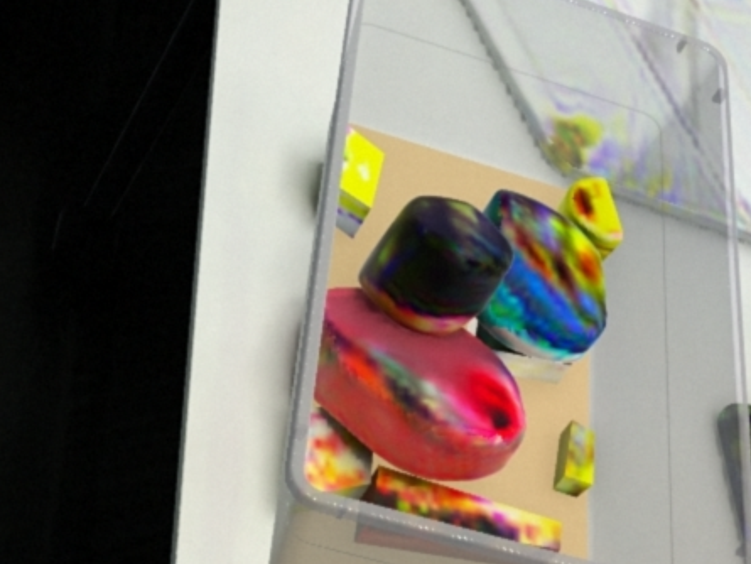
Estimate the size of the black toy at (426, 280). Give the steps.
Physical size ≈ 6.7 cm
Edges: (396, 323), (478, 209)
Apparent size = sqrt((478 - 396)^2 + (323 - 209)^2) = 140 px
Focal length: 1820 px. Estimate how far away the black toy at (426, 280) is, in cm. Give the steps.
Distance from the camera = focal length * physical size / apparent size = 1820 * 6.7 / 140 = 87.1 cm
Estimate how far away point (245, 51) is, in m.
0.98
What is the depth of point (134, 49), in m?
1.96
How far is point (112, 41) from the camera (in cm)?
195.7
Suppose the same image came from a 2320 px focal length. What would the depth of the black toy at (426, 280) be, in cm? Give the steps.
Distance from the camera = focal length * physical size / apparent size = 2320 * 6.7 / 140 = 111.0 cm
